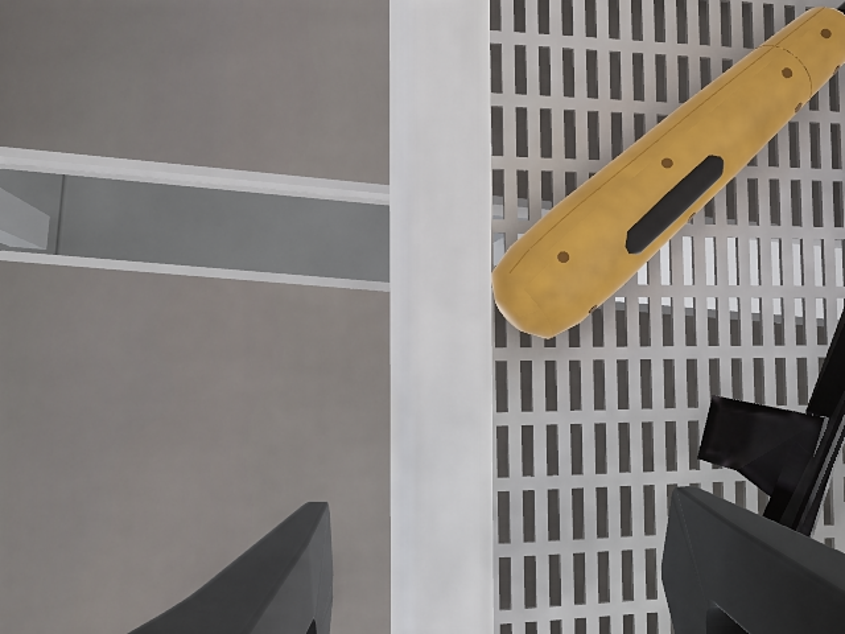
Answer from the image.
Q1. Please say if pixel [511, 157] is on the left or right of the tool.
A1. right

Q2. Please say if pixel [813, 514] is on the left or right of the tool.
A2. right

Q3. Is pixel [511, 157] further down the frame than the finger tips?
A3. no

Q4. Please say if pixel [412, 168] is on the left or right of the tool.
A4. left

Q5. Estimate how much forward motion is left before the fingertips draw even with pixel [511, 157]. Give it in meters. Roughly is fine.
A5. 0.14

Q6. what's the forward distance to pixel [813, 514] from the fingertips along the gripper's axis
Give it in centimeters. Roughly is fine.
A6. 5

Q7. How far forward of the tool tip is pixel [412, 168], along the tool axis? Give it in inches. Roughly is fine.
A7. 1

